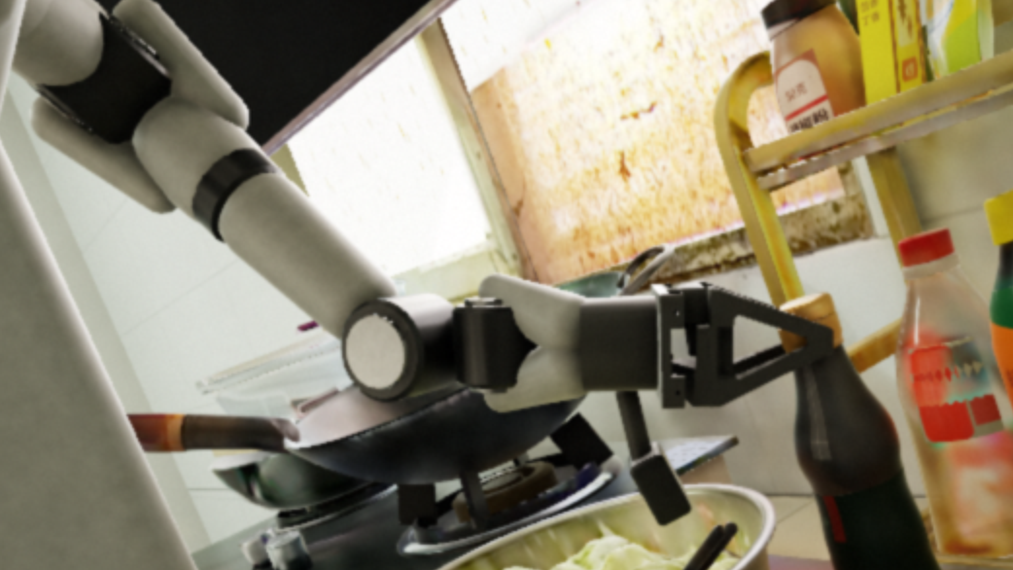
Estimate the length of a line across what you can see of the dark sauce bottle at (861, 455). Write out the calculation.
Actual span ≈ 5.9 cm
Opposite edges: (803, 475), (900, 442)
Span in pixels = √((900 - 803)² + (475 - 442)²) = 102 px
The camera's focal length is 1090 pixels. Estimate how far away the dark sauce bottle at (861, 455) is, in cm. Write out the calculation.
Distance from the camera = focal length · actual span / span in pixels = 1090 · 5.9 / 102 = 63.0 cm
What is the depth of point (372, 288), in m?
0.683
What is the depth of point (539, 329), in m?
0.646
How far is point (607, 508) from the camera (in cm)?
77.3
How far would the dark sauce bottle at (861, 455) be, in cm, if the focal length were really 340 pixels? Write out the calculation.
Distance from the camera = focal length · actual span / span in pixels = 340 · 5.9 / 102 = 19.7 cm
